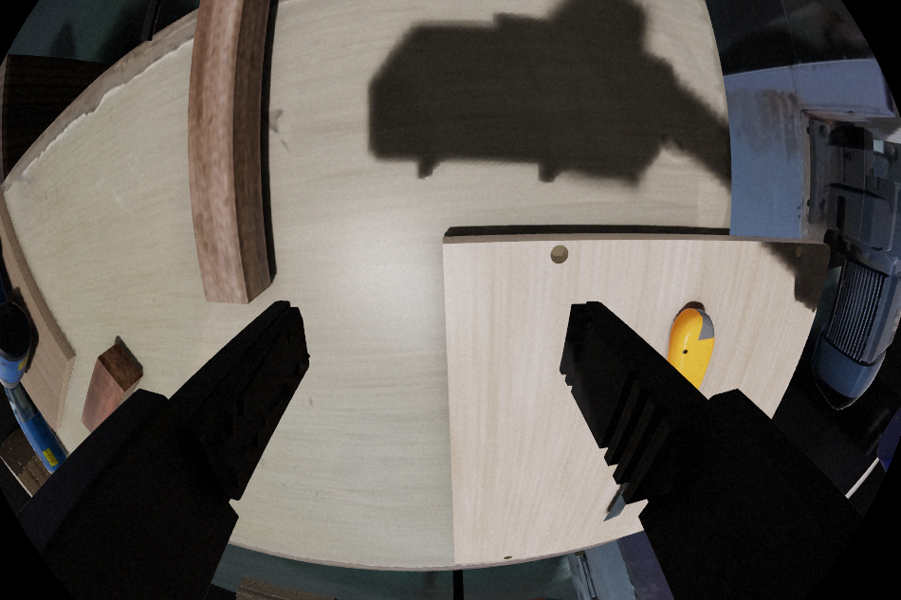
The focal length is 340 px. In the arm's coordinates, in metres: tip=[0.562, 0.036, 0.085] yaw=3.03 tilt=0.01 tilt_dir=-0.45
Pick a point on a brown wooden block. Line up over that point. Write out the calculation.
Brown wooden block: at (236, 33)
Spot straight below the gripper: (440, 229)
Offset right in the image ≈ -0.098 m
Offset up in the image ≈ 0.107 m
Image right, in the arm's axes = (cos(yaw), sin(yaw)) = (cos(3.03), sin(3.03)) = (-0.994, 0.111)
Image up, in the arm's axes = (-sin(yaw), cos(yaw)) = (-0.111, -0.994)
Move = offset right × image right + offset up × image up = -0.098 × (-0.994, 0.111) + 0.107 × (-0.111, -0.994) = (0.086, -0.117) m
Goal = tip + move = (0.562, 0.036) + (0.086, -0.117) = (0.648, -0.081) m
Length of the move = √(0.086² + (-0.117)²) = 0.145 m
Lined up before moving (within 0.02 m)? 0.145 ≥ 0.02, so no
